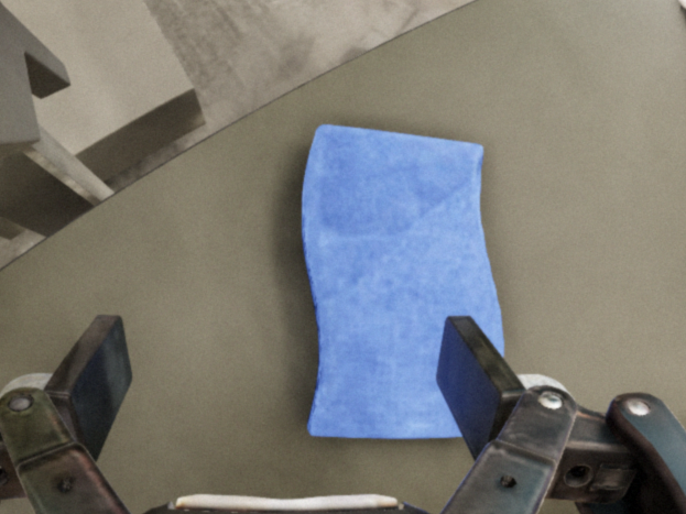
What is the depth value of the blue wavy slab located at [400, 218] (centimetres)?
Approximately 17.2 cm.
How far off is the spot at pixel [367, 152] from whoever took this picture (centimetres)?
Approximately 17.5 cm.
How long would a straight line from the spot at pixel [545, 290] to the blue wavy slab located at [400, 218] be (centimetres)?
Approximately 7.6 cm.
Determine whether the spot at pixel [139, 456] is positioned farther from the camera than the spot at pixel [545, 290].
No.
depth of the spot at pixel [425, 293]
In centimetres, please.
Approximately 16.8 cm.
